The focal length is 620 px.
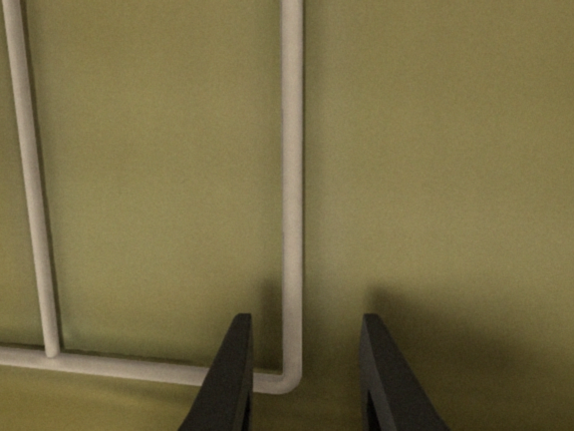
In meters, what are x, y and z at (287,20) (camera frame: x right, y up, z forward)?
(0.000, 0.039, 0.123)

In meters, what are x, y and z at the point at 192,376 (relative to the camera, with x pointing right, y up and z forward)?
(-0.023, -0.040, 0.153)

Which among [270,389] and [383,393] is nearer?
[383,393]

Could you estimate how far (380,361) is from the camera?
11.1cm

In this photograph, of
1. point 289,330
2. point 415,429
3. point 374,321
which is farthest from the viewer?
point 289,330

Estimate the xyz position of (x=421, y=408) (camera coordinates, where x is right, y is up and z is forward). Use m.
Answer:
(0.021, -0.031, 0.099)

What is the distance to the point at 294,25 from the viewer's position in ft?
0.41

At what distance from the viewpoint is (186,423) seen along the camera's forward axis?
9.6 centimetres

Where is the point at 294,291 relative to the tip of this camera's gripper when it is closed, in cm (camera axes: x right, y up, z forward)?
(-0.3, 0.7, 0.8)

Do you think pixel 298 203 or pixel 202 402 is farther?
pixel 298 203

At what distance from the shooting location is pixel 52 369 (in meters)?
0.16

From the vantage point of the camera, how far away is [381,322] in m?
0.12

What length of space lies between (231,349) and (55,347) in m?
0.07

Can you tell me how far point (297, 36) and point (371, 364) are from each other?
0.216 feet

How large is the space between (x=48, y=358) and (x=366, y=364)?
3.36 inches

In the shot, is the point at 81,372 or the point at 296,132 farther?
the point at 81,372

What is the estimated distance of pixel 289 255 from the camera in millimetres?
139

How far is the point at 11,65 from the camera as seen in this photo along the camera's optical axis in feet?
0.45

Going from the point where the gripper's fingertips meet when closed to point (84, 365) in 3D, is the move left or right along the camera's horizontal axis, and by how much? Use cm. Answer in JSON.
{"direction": "left", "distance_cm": 5.6}

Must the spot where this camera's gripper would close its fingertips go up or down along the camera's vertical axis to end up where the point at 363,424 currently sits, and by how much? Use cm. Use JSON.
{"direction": "down", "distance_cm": 1.9}

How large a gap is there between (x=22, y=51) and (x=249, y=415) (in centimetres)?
9.3

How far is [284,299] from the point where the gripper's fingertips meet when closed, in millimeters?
12

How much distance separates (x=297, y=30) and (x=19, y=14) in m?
0.06

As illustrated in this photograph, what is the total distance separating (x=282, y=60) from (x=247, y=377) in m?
0.06

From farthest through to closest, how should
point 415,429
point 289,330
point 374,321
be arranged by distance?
point 289,330
point 374,321
point 415,429

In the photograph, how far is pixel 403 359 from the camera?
0.11m

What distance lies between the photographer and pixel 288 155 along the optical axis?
0.13m
